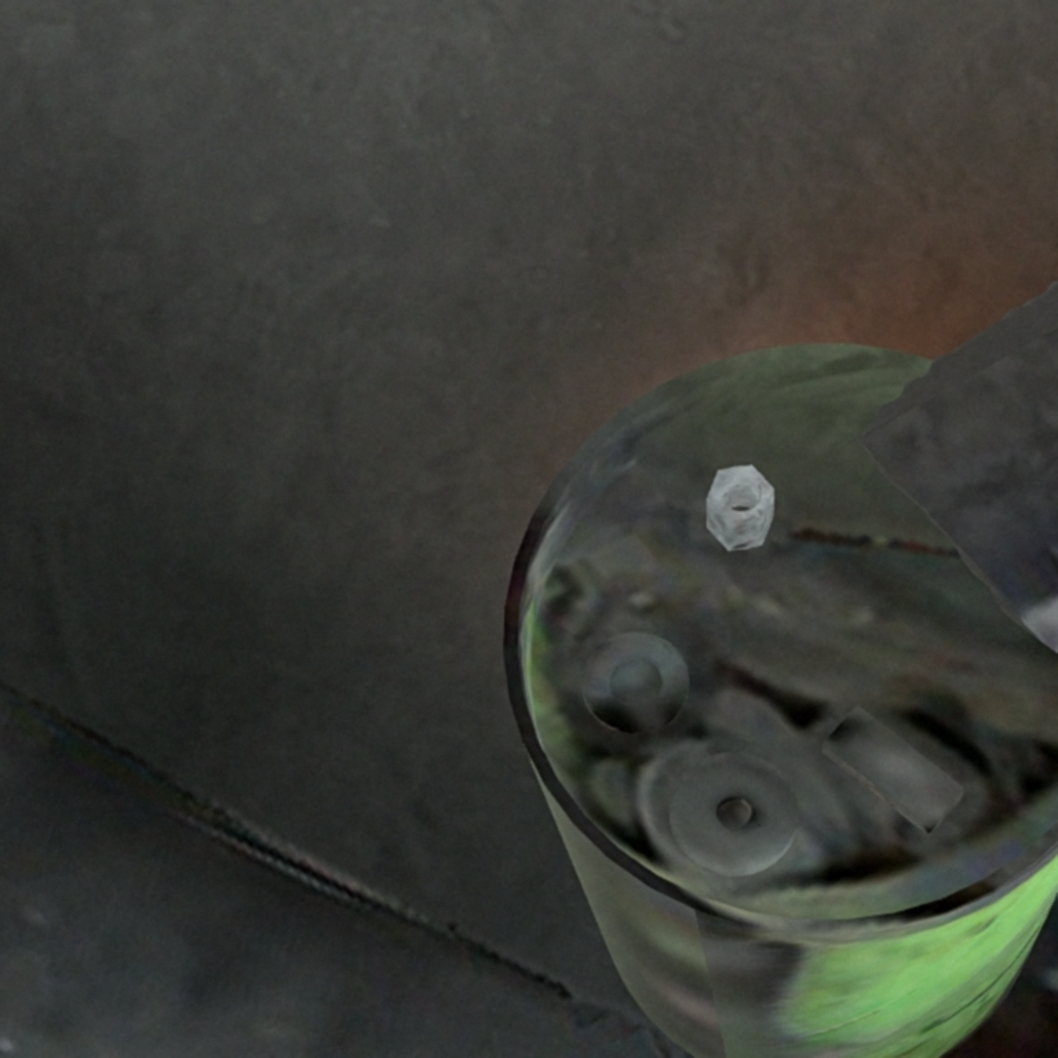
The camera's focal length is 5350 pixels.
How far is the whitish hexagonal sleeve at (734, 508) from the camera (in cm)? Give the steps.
Physical size ≈ 2.9 cm
Opposite edges: (707, 508), (773, 508)
Apparent size = 773 − 707 = 66 px
Distance = focal length × physical size ÷ apparent size = 5350 × 2.9 ÷ 66 = 235.1 cm
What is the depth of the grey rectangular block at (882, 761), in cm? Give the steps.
Physical size ≈ 5.7 cm
Opposite edges: (837, 726), (948, 813)
Apparent size = √((948 − 837)² + (813 − 726)²) = 141 px
Distance = focal length × physical size ÷ apparent size = 5350 × 5.7 ÷ 141 = 216.3 cm
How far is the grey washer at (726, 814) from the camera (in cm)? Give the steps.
Physical size ≈ 5.2 cm
Opposite edges: (669, 814), (797, 814)
Apparent size = 797 − 669 = 128 px
Distance = focal length × physical size ÷ apparent size = 5350 × 5.2 ÷ 128 = 217.3 cm
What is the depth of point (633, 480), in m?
2.23
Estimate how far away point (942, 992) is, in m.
2.25
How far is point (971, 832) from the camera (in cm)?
215.7
